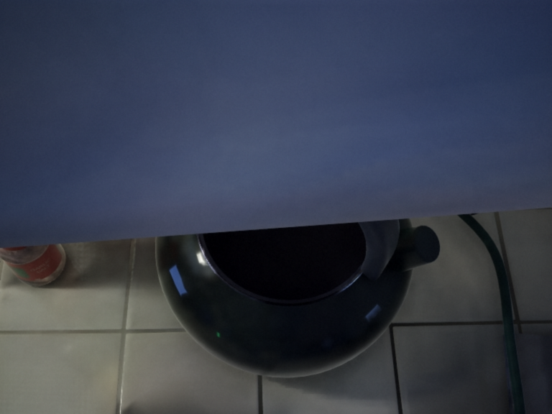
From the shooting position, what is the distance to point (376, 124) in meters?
0.281

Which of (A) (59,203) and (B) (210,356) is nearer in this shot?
(A) (59,203)

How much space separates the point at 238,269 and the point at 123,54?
360mm

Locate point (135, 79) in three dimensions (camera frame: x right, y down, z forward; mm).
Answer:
(-53, -48, 251)

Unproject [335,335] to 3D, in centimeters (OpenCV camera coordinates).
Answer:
(4.2, 9.1, 47.7)

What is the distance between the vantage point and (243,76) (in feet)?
0.825

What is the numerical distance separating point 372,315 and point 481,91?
10.02 inches

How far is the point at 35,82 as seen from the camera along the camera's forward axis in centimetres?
25.0

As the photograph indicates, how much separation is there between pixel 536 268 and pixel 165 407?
343 millimetres

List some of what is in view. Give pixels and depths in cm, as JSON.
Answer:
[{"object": "cord", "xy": [512, 374], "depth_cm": 51.1}]

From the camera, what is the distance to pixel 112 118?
270mm

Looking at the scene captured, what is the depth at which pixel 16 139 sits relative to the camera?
10.94 inches

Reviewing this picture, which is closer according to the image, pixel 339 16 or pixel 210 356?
pixel 339 16

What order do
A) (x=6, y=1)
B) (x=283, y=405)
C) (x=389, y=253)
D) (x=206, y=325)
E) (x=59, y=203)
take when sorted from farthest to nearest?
(x=283, y=405)
(x=206, y=325)
(x=389, y=253)
(x=59, y=203)
(x=6, y=1)

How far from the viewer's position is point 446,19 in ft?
0.755

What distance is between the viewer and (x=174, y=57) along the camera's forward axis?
24.2cm

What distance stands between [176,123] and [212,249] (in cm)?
32.5

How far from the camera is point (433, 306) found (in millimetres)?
578
